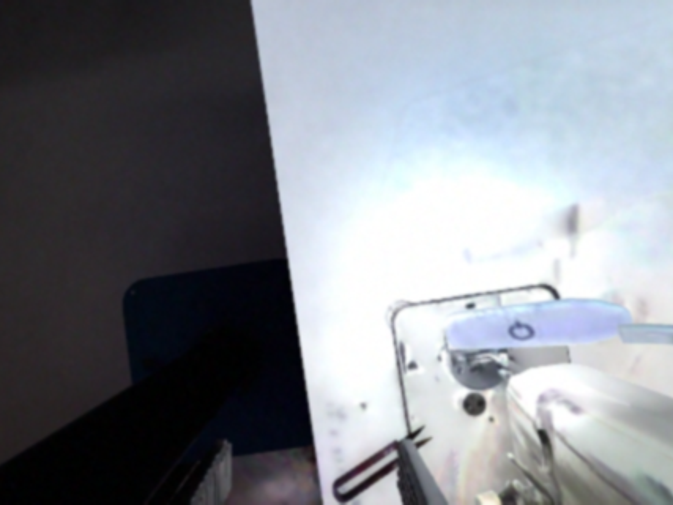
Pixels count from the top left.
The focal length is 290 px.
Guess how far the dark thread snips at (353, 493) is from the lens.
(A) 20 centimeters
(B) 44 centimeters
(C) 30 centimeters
C
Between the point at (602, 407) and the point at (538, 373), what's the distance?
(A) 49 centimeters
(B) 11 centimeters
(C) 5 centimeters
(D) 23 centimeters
C
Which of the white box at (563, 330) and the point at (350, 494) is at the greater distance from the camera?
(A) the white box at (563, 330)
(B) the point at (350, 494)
B
